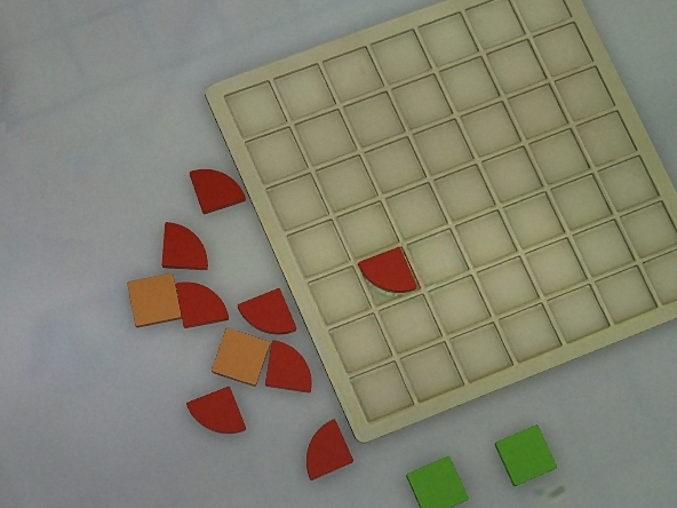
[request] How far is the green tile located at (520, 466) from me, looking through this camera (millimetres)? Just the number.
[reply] 815
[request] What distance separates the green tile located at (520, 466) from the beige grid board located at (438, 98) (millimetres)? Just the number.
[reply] 208
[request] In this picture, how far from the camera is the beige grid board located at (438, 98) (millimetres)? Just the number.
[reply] 868
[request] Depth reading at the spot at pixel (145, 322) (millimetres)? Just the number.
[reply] 825
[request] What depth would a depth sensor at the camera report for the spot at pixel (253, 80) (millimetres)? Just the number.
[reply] 863
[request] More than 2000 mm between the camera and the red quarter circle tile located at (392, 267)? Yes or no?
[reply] No
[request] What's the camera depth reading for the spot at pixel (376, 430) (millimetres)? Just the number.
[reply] 816
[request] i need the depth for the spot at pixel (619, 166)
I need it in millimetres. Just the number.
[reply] 863
